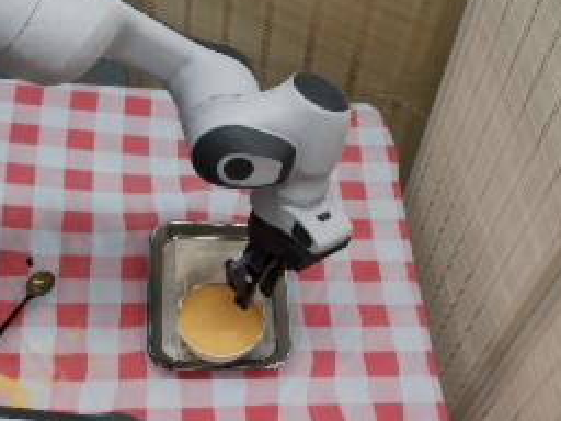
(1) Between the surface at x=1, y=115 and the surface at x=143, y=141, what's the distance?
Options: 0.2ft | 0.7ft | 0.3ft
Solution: 0.7ft
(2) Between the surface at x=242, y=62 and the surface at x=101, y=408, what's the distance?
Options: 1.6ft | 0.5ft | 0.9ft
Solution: 1.6ft
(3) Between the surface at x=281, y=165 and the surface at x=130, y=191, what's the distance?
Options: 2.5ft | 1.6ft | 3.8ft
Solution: 1.6ft
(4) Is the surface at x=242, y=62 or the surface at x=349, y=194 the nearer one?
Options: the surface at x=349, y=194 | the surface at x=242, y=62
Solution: the surface at x=242, y=62
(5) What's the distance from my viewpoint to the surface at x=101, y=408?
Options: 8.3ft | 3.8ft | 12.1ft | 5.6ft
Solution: 3.8ft
